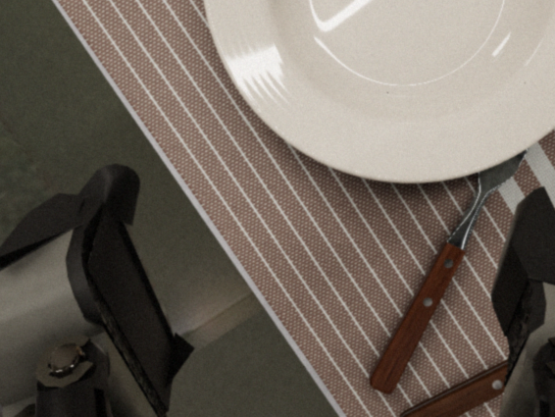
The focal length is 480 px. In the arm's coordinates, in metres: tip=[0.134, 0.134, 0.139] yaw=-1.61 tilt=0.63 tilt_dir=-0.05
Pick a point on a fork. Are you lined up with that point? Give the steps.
Fork: pixel (401, 354)
Going straight down, the gripper lands at: (321, 172)
Offset right in the picture ≈ 0.041 m
Offset up in the picture ≈ -0.110 m
Picture right, in the arm's axes = (cos(yaw), sin(yaw)) = (cos(-1.61), sin(-1.61)) = (-0.039, -0.999)
Picture up, in the arm's axes = (-sin(yaw), cos(yaw)) = (0.999, -0.039)
Move = offset right · picture right + offset up · picture up = 0.041 · (-0.039, -0.999) + (-0.110) · (0.999, -0.039) = (-0.111, -0.037) m
Goal = tip + move = (0.134, 0.134) + (-0.111, -0.037) = (0.023, 0.097) m
Length of the move = √((-0.111)² + (-0.037)²) = 0.117 m
Lined up (within 0.02 m)? 0.117 ≥ 0.02, so no
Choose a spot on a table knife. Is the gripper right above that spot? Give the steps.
Table knife: pixel (434, 410)
Going straight down, the gripper lands at: (321, 172)
Offset right in the picture ≈ 0.060 m
Offset up in the picture ≈ -0.147 m
Picture right, in the arm's axes = (cos(yaw), sin(yaw)) = (cos(-1.61), sin(-1.61)) = (-0.039, -0.999)
Picture up, in the arm's axes = (-sin(yaw), cos(yaw)) = (0.999, -0.039)
Move = offset right · picture right + offset up · picture up = 0.060 · (-0.039, -0.999) + (-0.147) · (0.999, -0.039) = (-0.149, -0.054) m
Goal = tip + move = (0.134, 0.134) + (-0.149, -0.054) = (-0.015, 0.080) m
Length of the move = √((-0.149)² + (-0.054)²) = 0.158 m
Lined up (within 0.02 m)? 0.158 ≥ 0.02, so no
